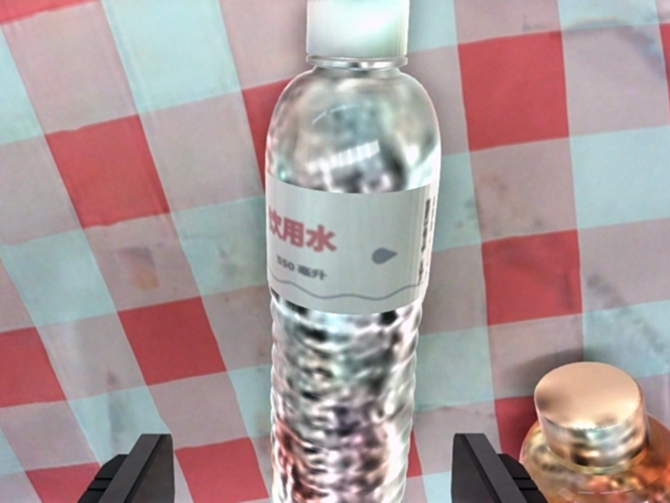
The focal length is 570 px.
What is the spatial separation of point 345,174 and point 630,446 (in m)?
0.148

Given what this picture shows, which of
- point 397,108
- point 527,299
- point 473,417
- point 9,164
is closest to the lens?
point 397,108

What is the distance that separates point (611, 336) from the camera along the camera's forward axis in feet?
0.818

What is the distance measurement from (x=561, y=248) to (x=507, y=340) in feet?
0.153

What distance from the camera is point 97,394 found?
0.860ft

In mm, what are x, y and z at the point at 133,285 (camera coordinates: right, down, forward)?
(-86, 15, 240)

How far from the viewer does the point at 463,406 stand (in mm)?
265

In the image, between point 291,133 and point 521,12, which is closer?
point 291,133

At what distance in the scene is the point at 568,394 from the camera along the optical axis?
8.85 inches

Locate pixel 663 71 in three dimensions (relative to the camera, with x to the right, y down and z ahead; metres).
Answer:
(0.112, -0.062, 0.199)

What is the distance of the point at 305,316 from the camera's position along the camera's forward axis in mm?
184

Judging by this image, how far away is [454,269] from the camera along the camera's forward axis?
23.7 cm

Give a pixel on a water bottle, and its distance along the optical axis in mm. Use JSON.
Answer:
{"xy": [338, 290], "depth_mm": 176}

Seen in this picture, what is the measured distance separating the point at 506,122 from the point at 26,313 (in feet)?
0.707

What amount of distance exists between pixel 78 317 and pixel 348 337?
5.24 inches

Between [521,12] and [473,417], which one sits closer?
[521,12]

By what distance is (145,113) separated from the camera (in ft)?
0.685

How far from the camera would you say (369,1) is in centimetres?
15.5
